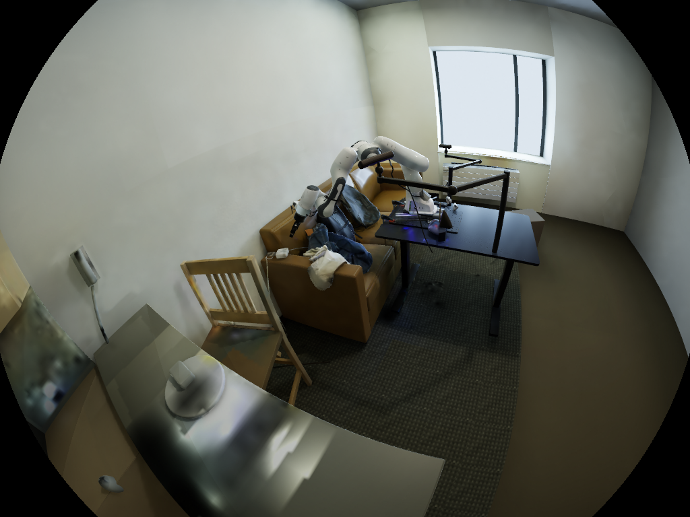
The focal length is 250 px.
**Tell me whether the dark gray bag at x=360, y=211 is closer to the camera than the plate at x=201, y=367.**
no

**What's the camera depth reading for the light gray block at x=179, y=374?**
Roughly 54.5 centimetres from the viewpoint.

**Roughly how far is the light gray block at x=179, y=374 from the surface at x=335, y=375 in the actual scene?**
approx 117.3 centimetres

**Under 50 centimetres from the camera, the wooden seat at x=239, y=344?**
no

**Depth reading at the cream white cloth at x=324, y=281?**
Approximately 135.4 centimetres.

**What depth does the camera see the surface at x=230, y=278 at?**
It's about 103.3 centimetres away.

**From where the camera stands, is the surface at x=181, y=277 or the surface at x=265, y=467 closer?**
The closer one is the surface at x=265, y=467.

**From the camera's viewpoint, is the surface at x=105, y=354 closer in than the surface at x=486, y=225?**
yes

